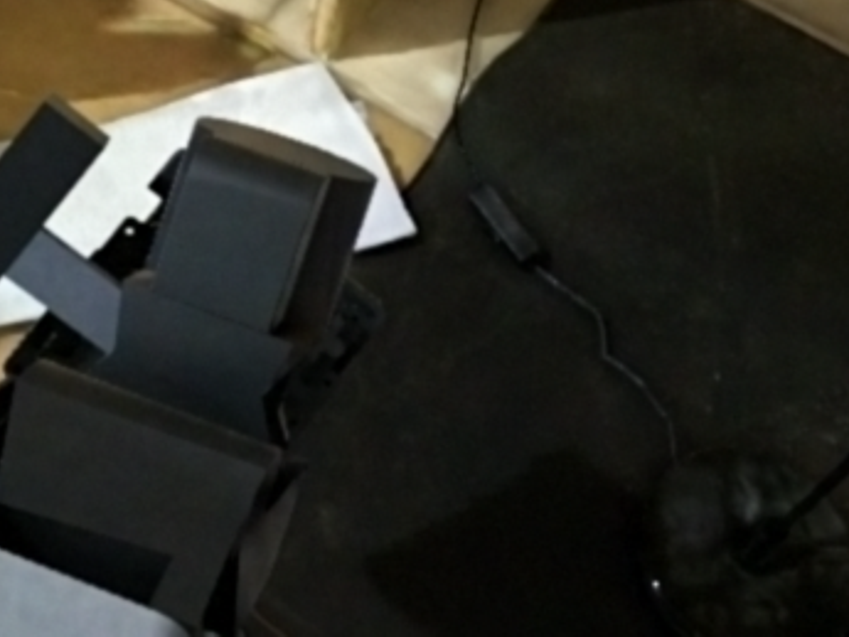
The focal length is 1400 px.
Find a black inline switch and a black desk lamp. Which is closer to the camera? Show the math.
Black inline switch: pixel (490, 207), depth ~ 85.7 cm
Black desk lamp: pixel (746, 544), depth ~ 74.7 cm
Depths: 74.7 < 85.7
Answer: black desk lamp
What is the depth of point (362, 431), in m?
0.792
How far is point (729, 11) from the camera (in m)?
0.985
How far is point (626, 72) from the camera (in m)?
0.940
